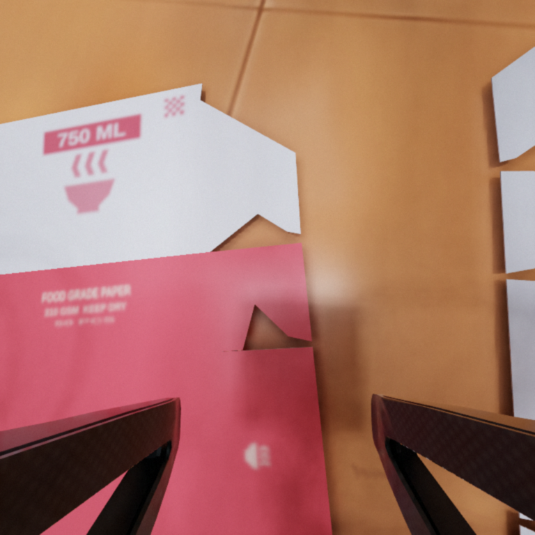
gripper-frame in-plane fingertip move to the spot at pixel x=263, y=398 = left: 6 millimeters / down: 21 millimeters
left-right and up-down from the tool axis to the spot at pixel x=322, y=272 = right: 30 millimeters / up: 50 millimeters
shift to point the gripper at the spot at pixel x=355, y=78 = right: 56 millimeters / up: 180 millimeters
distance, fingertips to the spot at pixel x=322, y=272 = 85 millimeters
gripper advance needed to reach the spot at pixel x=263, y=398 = 57 millimeters
